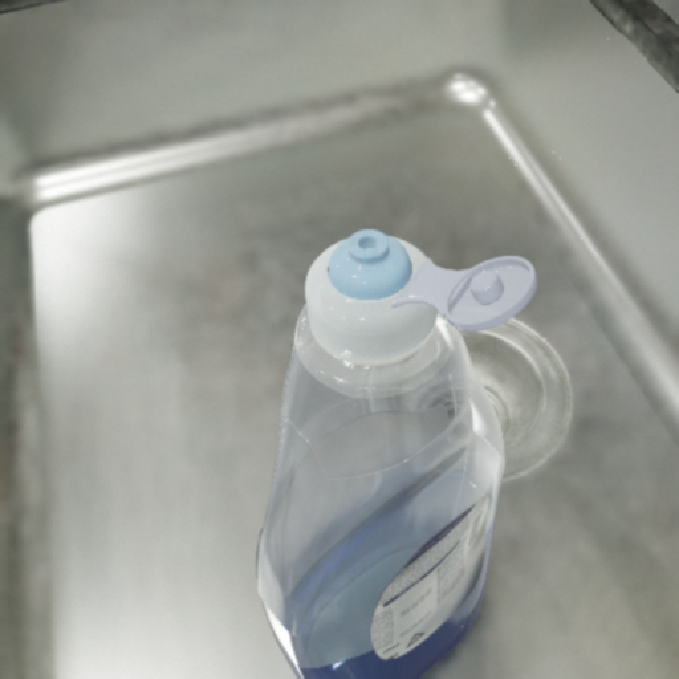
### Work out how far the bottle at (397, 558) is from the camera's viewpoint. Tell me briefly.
Close to 0.229 metres.

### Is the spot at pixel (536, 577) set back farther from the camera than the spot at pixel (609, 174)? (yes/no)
No

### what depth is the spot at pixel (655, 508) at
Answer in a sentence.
It's roughly 0.377 metres from the lens.

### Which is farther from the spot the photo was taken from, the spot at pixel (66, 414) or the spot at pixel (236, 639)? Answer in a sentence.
The spot at pixel (66, 414) is the farther one.

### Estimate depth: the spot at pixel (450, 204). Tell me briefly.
Around 0.517 metres.

